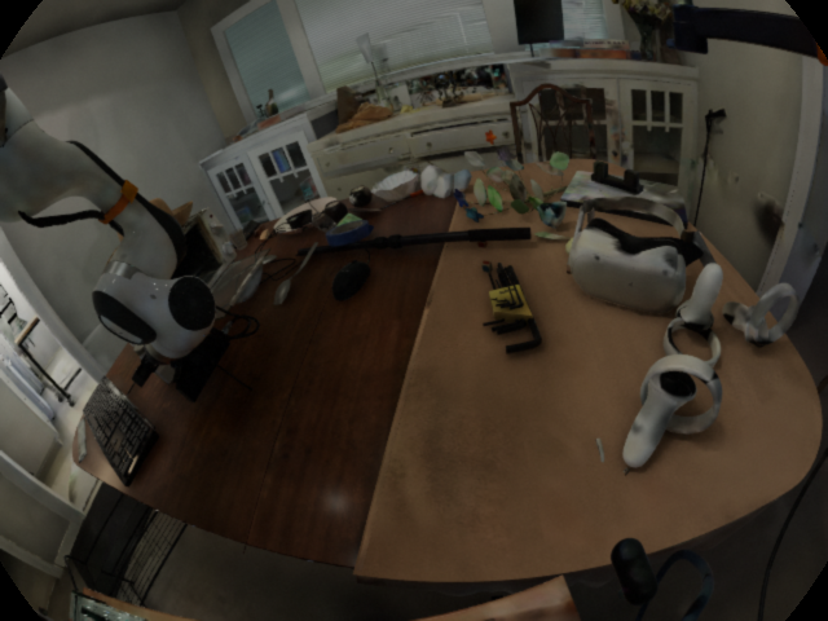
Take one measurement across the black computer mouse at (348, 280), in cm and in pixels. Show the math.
True size ~ 9.2 cm
Opposite edges: (333, 296), (366, 263)
Size in pixels = sqrt((366 - 333)**2 + (296 - 263)**2) = 47 px
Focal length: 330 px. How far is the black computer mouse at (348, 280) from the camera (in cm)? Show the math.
Depth = focal length * true size / size in pixels = 330 * 9.2 / 47 = 64.6 cm
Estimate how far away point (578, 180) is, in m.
0.728
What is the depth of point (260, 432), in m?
0.428
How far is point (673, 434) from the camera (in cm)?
27.4
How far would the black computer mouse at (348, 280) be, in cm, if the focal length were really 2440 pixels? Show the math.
Depth = focal length * true size / size in pixels = 2440 * 9.2 / 47 = 477.6 cm
